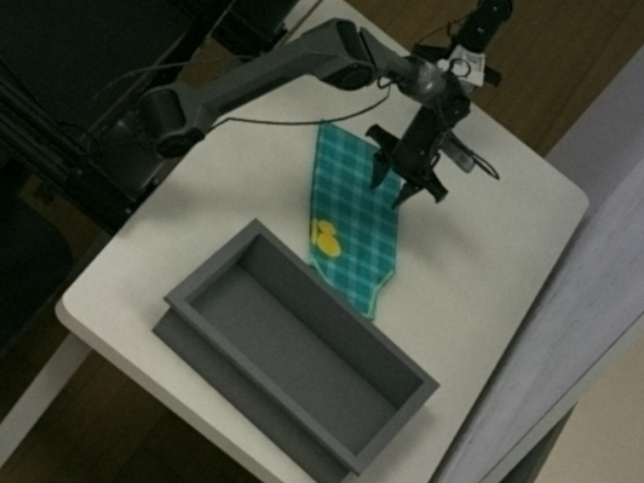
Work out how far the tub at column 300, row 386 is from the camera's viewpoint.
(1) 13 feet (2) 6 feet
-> (1) 13 feet
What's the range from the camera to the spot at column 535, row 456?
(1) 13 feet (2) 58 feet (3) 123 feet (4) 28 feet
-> (1) 13 feet
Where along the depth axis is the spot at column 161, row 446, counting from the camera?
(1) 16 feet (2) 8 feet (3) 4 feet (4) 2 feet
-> (1) 16 feet
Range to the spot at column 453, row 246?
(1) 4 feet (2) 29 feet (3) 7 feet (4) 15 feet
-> (4) 15 feet
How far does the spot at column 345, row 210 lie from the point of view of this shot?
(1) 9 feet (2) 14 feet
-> (2) 14 feet
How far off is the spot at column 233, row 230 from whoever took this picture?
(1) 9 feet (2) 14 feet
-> (2) 14 feet
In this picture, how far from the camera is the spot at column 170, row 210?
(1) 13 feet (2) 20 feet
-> (1) 13 feet
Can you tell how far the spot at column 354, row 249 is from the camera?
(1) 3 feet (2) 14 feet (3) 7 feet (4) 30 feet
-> (2) 14 feet
